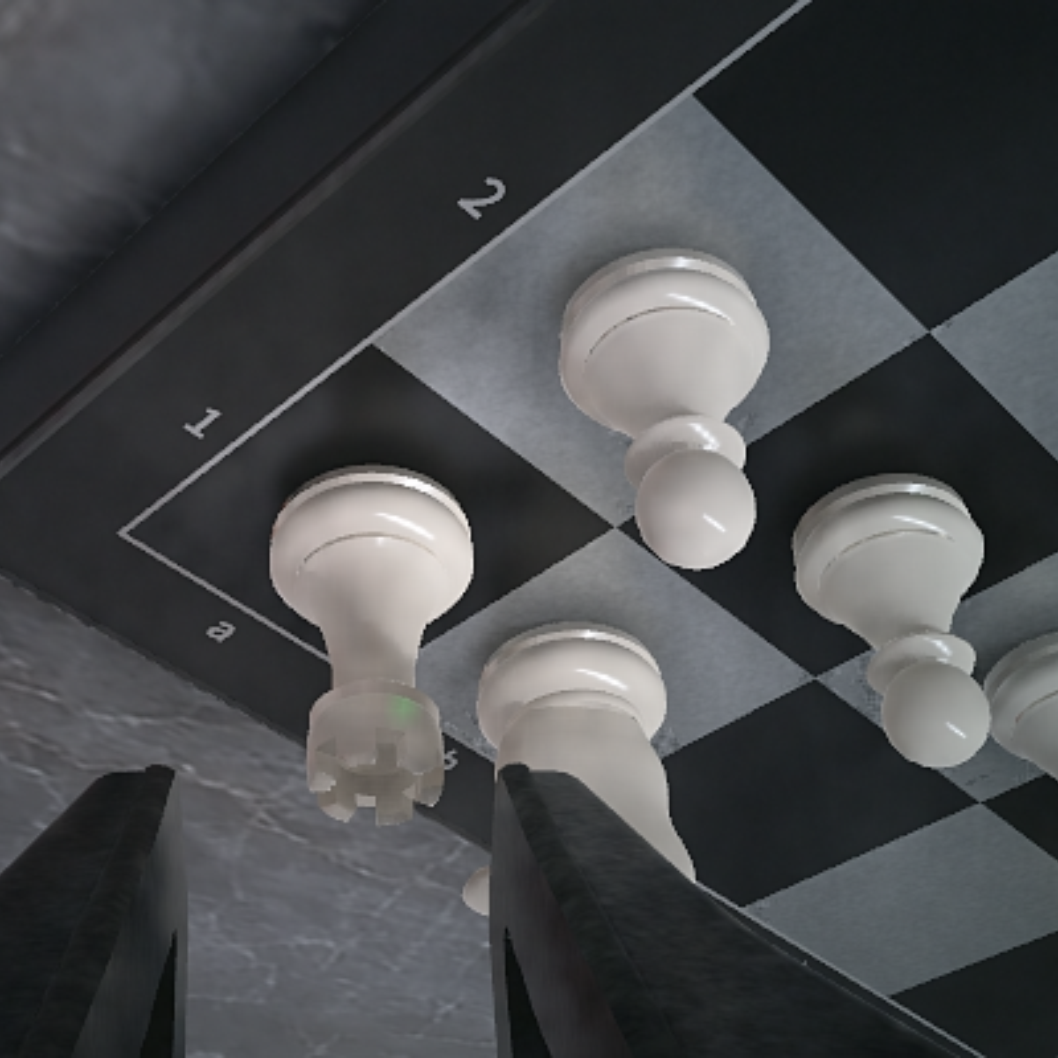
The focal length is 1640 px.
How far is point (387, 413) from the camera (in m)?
0.139
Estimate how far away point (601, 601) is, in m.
0.156
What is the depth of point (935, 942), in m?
0.203
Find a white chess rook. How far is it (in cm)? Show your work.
Location: (342, 525)
Edges: (371, 465), (371, 806)
Span in pixels = 806 - 465 = 341 px
True span ≈ 2.9 cm
Depth = focal length × true span / span in pixels = 1640 × 2.9 / 341 = 13.9 cm
